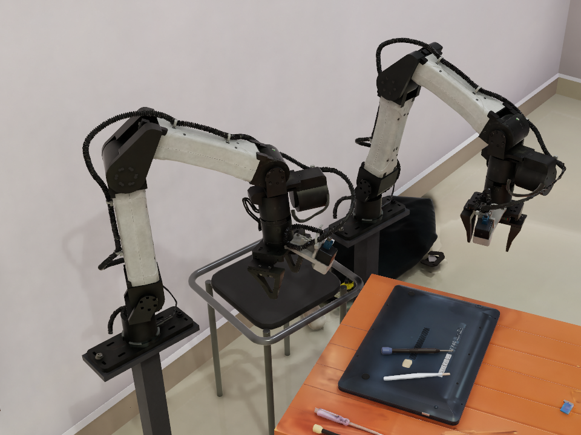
I need to know if the chair at (278, 313) is closer than 300 centimetres to the camera. Answer yes or no.
Yes
In this picture, how far from the camera is the dark flat rectangular panel at (400, 406)?
Depth: 132 centimetres.
distance camera pixel (269, 263)
142 centimetres or so.
